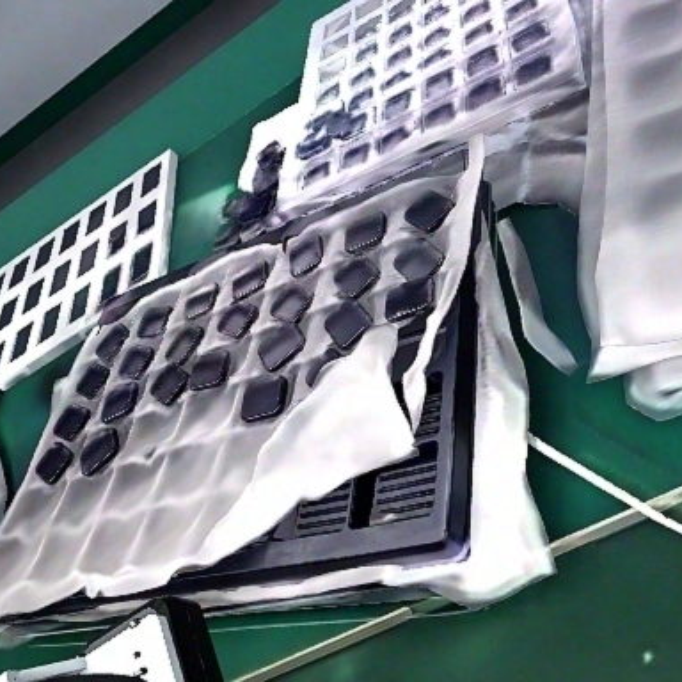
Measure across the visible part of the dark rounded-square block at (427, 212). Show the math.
Physical span ≈ 4.0 cm
Edges: (417, 227), (440, 193)
Apparent span = √((440 − 417)² + (227 − 193)²) = 41 px
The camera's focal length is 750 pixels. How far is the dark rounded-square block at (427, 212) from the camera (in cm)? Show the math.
Distance from the camera = focal length × physical span ÷ apparent span = 750 × 4.0 ÷ 41 = 73.2 cm
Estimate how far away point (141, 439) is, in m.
0.734
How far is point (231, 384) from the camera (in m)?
0.701
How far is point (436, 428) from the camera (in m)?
0.554
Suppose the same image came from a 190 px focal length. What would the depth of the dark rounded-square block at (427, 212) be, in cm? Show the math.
Distance from the camera = focal length × physical span ÷ apparent span = 190 × 4.0 ÷ 41 = 18.5 cm
